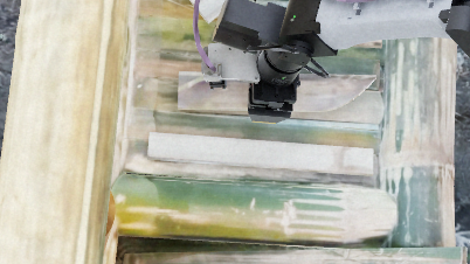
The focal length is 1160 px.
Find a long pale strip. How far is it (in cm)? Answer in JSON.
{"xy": [175, 148], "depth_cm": 162.4}
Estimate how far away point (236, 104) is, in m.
1.631
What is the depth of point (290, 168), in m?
1.628
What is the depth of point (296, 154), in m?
1.637
